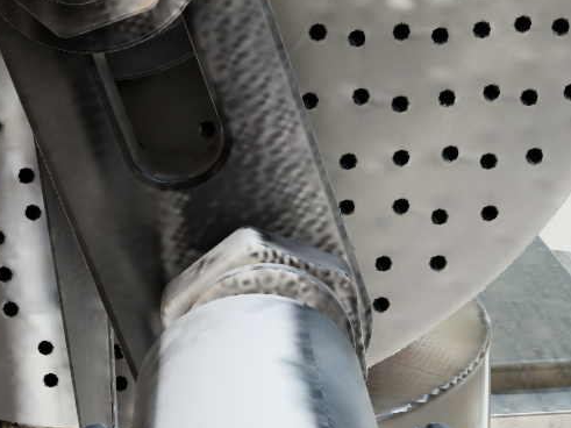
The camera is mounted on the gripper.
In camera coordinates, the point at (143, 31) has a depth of 5.5 inches.
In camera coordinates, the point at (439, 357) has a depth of 13.5 inches.
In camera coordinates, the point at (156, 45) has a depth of 6.5 inches.
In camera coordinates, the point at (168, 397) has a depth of 4.4 inches.
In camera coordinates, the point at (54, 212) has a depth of 6.7 inches.
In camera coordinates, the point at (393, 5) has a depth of 6.7 inches.
